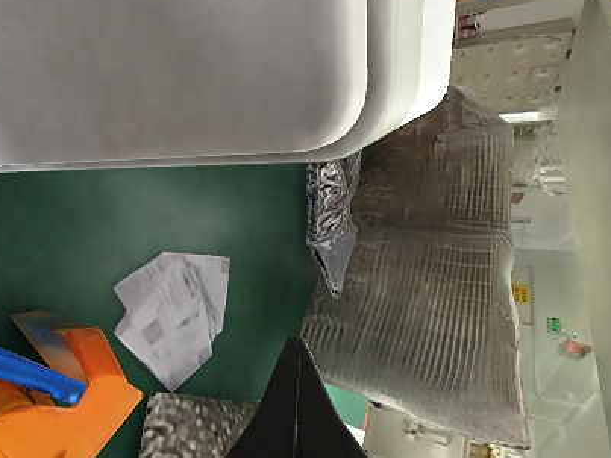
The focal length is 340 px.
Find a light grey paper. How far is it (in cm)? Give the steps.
Position in the image: (169, 338)
Edges: (161, 383), (173, 253)
Size in pixels = sqrt((173 - 161)^2 + (383 - 253)^2) = 131 px
Physical size: about 10.6 cm
Depth = focal length * physical size / size in pixels = 340 * 10.6 / 131 = 27.5 cm
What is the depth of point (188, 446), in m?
0.270
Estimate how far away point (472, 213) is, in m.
0.579
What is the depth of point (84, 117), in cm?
8.6
